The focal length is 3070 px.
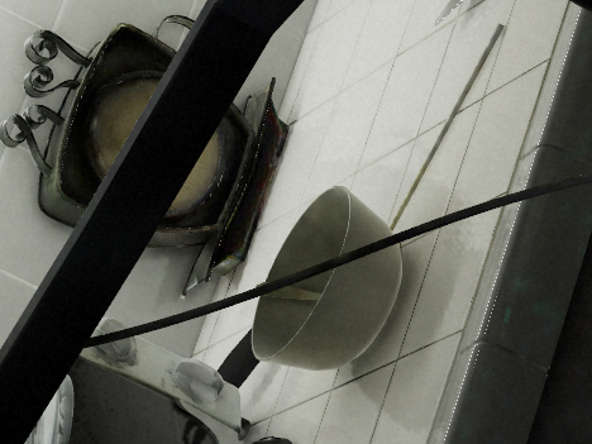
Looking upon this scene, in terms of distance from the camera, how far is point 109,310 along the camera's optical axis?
8.772 feet

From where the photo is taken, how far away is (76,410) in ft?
7.561

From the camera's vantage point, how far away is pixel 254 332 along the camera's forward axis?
2.343 metres

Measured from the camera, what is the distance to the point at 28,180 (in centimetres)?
267.2

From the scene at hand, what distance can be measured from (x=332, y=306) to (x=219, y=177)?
475 millimetres

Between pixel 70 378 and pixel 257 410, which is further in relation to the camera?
pixel 257 410

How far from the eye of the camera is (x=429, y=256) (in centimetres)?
227.1

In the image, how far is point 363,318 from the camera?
2256mm

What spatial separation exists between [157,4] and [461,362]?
75.0 centimetres

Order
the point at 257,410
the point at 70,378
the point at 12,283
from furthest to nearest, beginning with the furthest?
the point at 12,283, the point at 257,410, the point at 70,378

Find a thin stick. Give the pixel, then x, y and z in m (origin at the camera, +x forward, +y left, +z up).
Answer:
(431, 152), at (2.359, -0.105, 0.053)

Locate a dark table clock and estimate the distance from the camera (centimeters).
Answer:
[101, 94], 266.7 centimeters

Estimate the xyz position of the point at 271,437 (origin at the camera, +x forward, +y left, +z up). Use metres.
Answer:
(2.360, 0.019, -0.165)

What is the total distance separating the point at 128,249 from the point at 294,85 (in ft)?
4.125

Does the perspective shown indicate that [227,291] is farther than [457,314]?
Yes

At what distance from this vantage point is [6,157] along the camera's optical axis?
266.9cm

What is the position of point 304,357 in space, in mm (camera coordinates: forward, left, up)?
(2270, -6, -100)

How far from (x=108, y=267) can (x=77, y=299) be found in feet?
0.077

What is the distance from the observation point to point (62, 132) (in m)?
2.651
